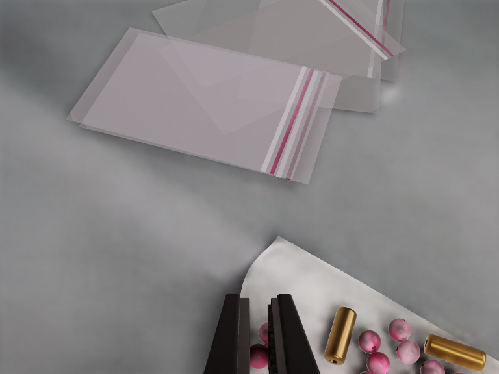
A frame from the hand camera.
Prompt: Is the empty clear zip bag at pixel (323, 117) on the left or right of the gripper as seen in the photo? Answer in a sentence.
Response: I'm going with right.

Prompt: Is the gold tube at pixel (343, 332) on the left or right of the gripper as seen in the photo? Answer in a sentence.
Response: I'm going with right.

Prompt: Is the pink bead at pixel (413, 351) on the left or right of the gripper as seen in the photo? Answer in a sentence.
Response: I'm going with right.

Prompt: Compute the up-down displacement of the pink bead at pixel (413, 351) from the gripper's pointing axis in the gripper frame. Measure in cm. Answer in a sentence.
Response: Shift 1.3 cm down to line up.

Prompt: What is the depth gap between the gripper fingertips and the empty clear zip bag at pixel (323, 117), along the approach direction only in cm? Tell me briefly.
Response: Still 9.7 cm.

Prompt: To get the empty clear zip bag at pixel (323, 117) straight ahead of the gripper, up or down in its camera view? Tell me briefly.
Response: Up.

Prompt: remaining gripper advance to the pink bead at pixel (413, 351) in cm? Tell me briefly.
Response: Around 1.1 cm to go.

